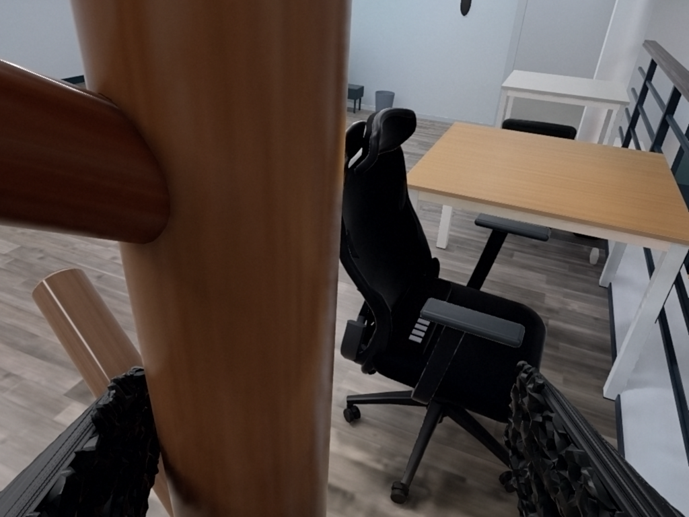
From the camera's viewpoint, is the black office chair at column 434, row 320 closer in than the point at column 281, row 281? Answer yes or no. No
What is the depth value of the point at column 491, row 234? About 67 in
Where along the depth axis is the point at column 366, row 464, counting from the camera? About 67 in
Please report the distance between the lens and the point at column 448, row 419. About 74 in
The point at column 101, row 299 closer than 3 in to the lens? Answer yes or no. No
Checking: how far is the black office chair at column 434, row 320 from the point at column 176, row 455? About 46 in
